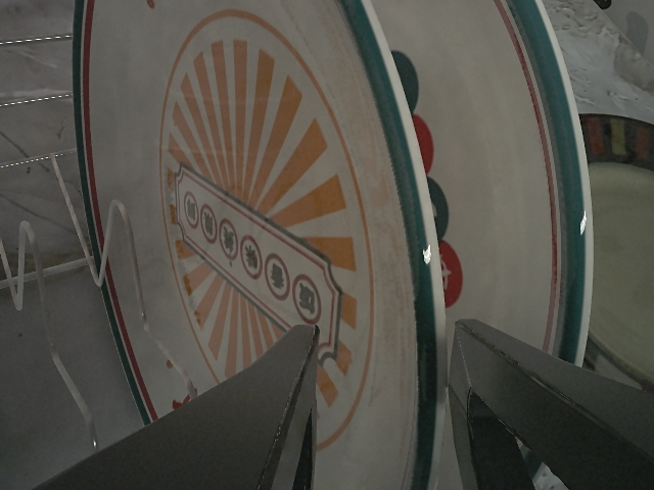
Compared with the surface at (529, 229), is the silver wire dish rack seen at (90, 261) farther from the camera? yes
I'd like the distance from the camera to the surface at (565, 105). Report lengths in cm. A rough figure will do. 9
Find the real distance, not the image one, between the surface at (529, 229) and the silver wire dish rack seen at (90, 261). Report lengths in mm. 191
